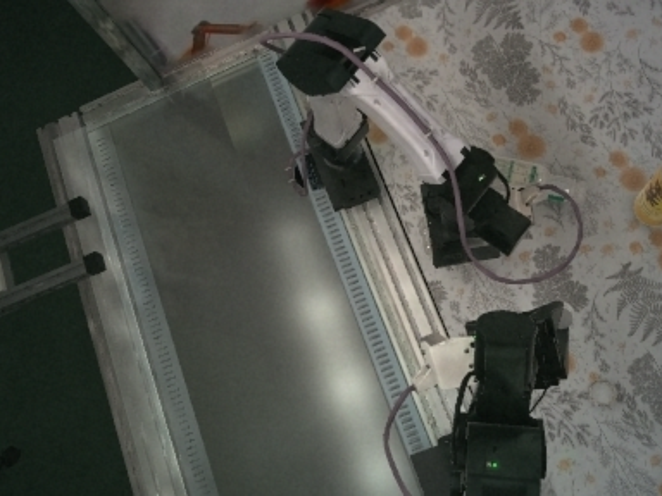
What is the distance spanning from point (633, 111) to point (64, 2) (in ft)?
6.48

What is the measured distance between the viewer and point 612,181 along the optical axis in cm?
117.2

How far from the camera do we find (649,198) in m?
1.06

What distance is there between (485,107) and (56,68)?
1670 millimetres

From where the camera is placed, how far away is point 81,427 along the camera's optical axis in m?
2.03

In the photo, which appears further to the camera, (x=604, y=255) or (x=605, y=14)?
(x=605, y=14)

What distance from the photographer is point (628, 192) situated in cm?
116.4

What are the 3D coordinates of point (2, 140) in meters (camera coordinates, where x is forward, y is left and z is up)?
(2.318, 1.089, 0.357)

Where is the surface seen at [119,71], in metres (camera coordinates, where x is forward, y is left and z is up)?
(2.302, 0.695, 0.582)

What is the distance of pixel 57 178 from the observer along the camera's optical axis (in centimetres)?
137.5

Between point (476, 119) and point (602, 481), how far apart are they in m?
0.63

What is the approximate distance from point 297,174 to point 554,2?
22.06 inches

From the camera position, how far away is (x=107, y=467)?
1985 mm

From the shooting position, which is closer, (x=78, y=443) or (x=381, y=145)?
(x=381, y=145)

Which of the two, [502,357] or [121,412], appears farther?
[121,412]

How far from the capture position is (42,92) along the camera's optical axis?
7.667 ft

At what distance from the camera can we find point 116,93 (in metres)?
1.39
